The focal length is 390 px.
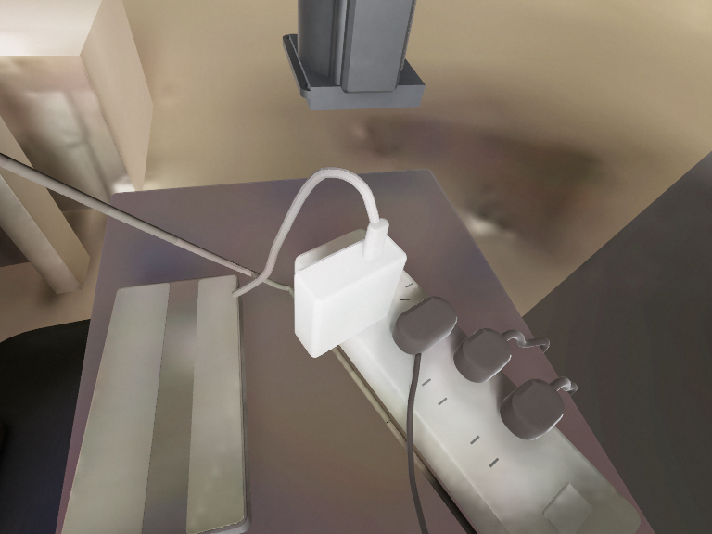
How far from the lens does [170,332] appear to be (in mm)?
217

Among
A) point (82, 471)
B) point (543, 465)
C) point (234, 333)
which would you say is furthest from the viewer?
point (234, 333)

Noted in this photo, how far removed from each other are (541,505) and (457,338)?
0.09 m

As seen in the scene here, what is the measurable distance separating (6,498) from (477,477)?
2.052ft

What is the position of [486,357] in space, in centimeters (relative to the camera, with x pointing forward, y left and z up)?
(20.5, -6.9, -4.8)

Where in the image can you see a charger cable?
(355, 182)

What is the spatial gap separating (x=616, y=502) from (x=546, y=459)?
3.4 centimetres

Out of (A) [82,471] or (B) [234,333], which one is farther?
(B) [234,333]

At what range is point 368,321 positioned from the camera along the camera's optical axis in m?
0.22

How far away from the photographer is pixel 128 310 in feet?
0.73

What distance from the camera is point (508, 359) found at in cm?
20.8

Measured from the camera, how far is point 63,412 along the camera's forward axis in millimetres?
562

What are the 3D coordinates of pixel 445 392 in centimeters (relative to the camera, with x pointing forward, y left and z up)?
(20.8, -4.8, -6.8)

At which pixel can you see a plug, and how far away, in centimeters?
(476, 367), 20.2 centimeters

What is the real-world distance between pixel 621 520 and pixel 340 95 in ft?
0.78

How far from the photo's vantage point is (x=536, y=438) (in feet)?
0.65

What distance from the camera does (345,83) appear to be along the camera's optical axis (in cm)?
17.9

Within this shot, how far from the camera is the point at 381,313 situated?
224mm

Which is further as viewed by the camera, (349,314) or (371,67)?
(349,314)
